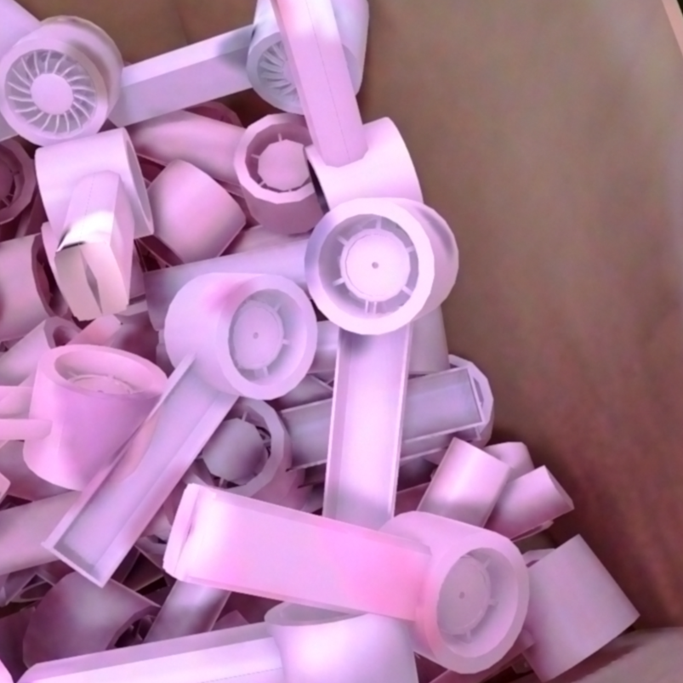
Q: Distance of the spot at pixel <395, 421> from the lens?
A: 44.6 cm
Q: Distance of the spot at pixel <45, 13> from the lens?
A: 58.6 cm
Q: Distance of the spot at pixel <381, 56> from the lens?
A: 51.8 cm
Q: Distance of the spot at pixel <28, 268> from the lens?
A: 54.5 cm
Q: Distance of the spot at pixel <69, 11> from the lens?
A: 59.0 cm
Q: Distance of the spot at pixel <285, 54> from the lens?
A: 47.5 cm
